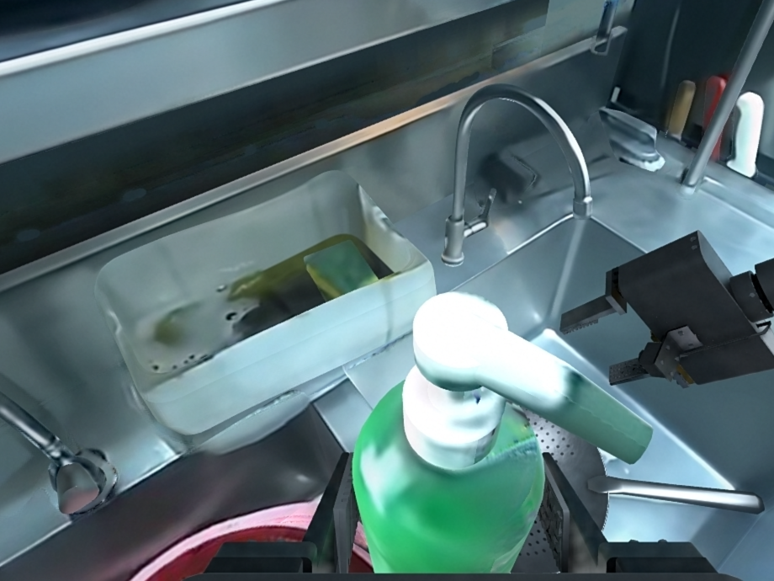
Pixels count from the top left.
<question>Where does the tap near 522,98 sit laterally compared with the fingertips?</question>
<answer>Close to 9.1 cm to the right.</answer>
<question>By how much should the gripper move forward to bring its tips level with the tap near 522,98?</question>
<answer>Around 32.3 cm to go.</answer>
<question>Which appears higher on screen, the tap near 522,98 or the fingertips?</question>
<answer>The tap near 522,98 is higher in the photo.</answer>
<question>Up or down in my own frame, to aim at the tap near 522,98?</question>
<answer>Shift up, then it points at the tap near 522,98.</answer>
